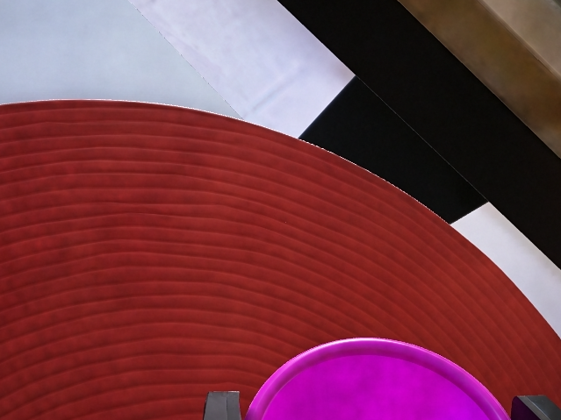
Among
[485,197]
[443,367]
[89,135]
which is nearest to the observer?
[443,367]

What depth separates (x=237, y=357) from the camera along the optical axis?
0.240m

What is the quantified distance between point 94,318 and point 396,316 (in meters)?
0.106

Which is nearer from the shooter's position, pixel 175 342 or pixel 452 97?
pixel 175 342

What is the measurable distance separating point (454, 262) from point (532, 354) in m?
0.045

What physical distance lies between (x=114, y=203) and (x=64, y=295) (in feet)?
0.114

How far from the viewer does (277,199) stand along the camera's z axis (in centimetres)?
26.7

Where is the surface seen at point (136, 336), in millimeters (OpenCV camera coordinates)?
(-44, 39, 229)

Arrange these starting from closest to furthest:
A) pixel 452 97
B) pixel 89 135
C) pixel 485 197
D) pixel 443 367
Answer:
pixel 443 367
pixel 89 135
pixel 452 97
pixel 485 197

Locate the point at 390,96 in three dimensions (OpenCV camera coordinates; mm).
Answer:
(57, -58, 395)

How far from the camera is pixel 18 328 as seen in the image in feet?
0.711

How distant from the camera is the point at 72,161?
24.2 cm

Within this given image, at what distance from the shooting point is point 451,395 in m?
0.172

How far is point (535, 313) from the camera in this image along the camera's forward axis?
29.4 centimetres

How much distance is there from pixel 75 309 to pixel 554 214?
25.3 centimetres

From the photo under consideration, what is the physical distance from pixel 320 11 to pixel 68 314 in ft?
0.730

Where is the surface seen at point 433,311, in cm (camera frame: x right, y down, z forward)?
(5.5, 3.7, 27.5)

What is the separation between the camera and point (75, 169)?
0.242 m

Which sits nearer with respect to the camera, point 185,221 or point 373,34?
point 185,221

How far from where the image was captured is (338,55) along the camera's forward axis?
1.305 feet

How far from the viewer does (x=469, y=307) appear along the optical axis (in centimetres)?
28.2

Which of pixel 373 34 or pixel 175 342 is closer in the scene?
pixel 175 342

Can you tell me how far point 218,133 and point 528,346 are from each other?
0.141 metres
